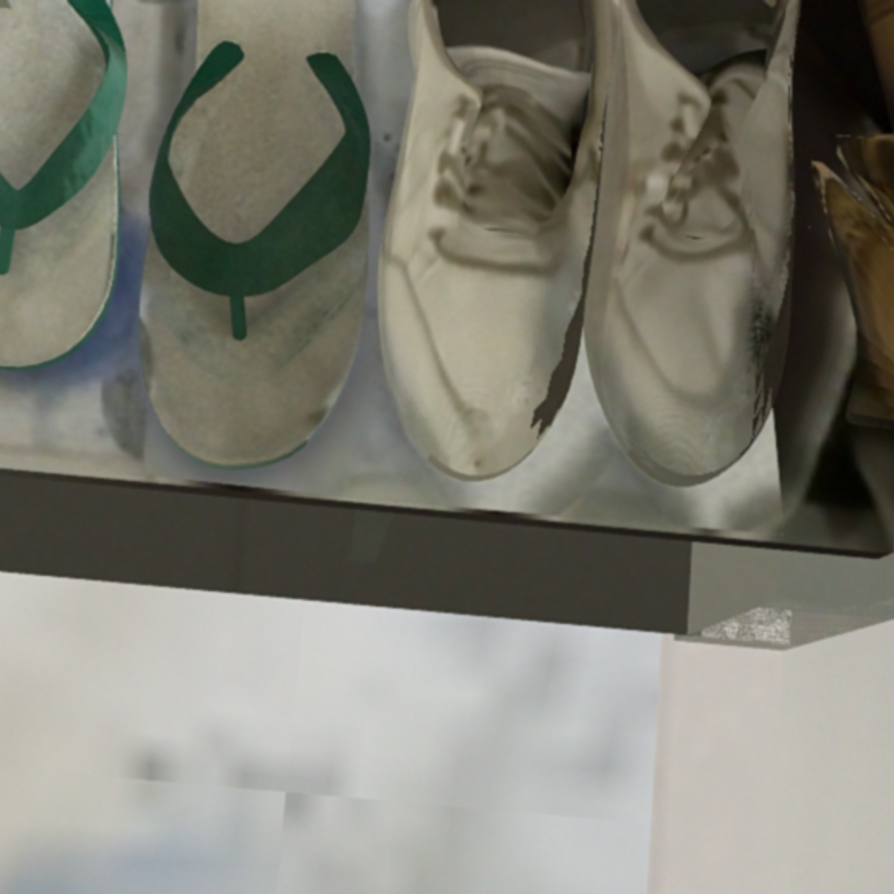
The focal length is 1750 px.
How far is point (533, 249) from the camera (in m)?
0.802
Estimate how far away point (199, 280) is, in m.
0.817
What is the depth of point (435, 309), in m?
0.809
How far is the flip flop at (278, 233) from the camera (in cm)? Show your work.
Real span ≈ 10.7 cm
Endpoints: (149, 228), (369, 238)
Span in the image = √((369 - 149)² + (238 - 228)²) = 220 px
Distance from the camera = focal length · real span / span in the image = 1750 · 10.7 / 220 = 85.1 cm
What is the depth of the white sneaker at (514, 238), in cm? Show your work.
Real span ≈ 10.4 cm
Endpoints: (384, 223), (592, 247)
Span in the image = √((592 - 384)² + (247 - 223)²) = 209 px
Distance from the camera = focal length · real span / span in the image = 1750 · 10.4 / 209 = 87.1 cm
